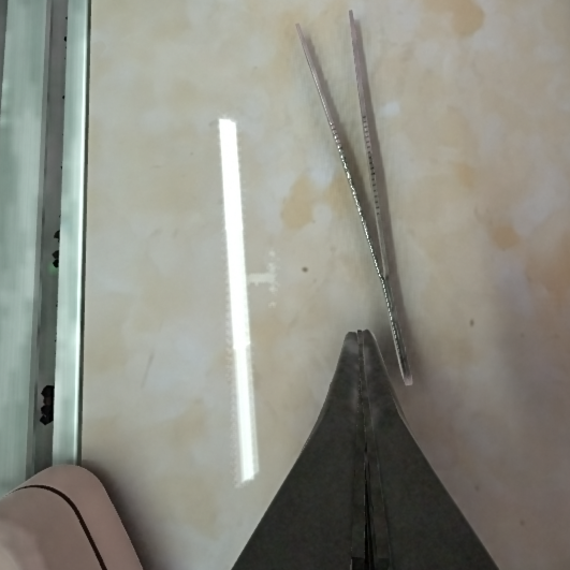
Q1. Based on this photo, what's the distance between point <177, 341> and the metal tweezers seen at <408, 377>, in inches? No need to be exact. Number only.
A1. 3

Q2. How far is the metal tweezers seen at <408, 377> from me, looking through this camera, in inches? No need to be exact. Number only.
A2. 4

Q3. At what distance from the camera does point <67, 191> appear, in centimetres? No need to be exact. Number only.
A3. 14

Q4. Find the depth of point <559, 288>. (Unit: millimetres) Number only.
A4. 104

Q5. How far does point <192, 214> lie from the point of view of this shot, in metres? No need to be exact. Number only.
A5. 0.13

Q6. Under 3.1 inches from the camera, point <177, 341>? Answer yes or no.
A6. No.

